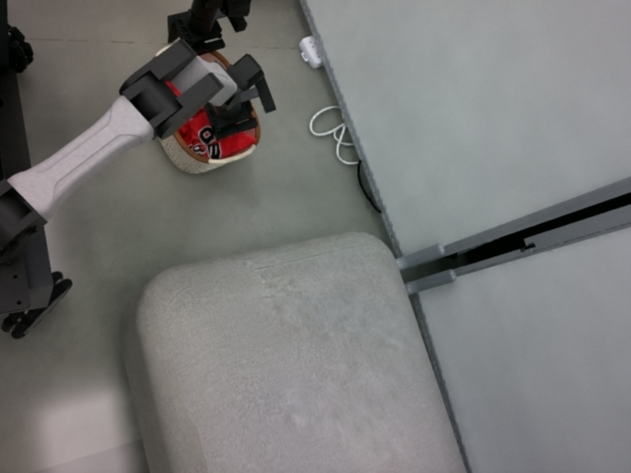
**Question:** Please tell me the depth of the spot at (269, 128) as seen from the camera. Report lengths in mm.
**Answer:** Approximately 1560 millimetres.

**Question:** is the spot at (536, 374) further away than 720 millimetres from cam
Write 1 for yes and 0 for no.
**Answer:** 1

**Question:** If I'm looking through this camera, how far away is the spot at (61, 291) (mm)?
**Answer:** Depth: 1076 millimetres.

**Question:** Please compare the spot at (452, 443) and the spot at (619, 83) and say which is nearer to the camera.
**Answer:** The nearer one is the spot at (619, 83).

